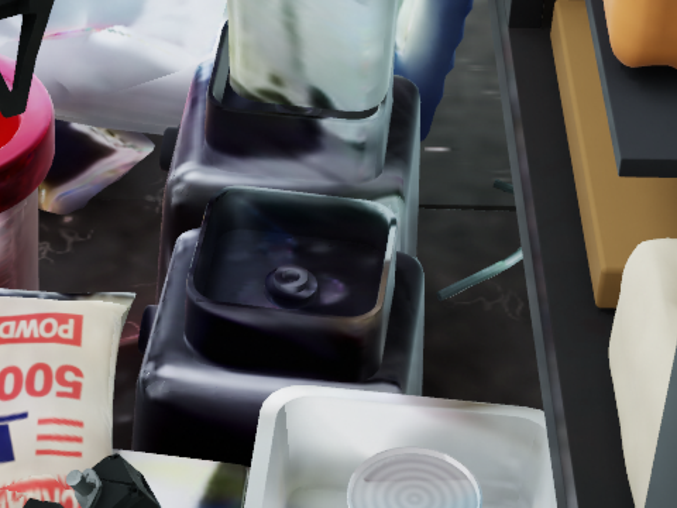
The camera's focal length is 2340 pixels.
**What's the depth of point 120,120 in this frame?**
1.90 metres.

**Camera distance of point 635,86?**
1.17 metres.

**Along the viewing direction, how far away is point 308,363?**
1.50 metres.

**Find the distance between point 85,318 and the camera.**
1.41 metres.

